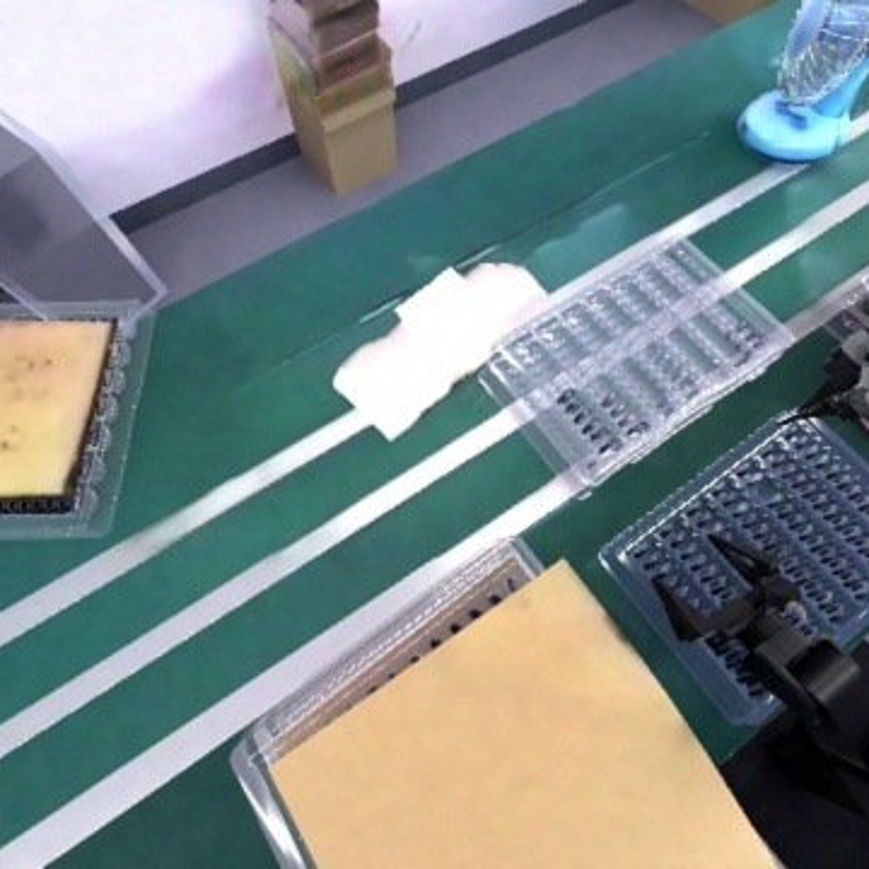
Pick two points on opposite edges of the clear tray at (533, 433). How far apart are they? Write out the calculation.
Physical span ≈ 27.4 cm
Edge pixels: (480, 370), (586, 496)
Apparent span = sqrt((586 - 480)^2 + (496 - 370)^2) = 165 px
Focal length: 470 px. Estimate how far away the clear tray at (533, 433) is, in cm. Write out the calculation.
Distance from the camera = focal length * physical span / apparent span = 470 * 27.4 / 165 = 78.0 cm
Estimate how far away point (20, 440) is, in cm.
75.8
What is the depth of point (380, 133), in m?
1.853
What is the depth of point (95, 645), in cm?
69.0
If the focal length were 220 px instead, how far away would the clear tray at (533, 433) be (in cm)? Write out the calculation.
Distance from the camera = focal length * physical span / apparent span = 220 * 27.4 / 165 = 36.5 cm
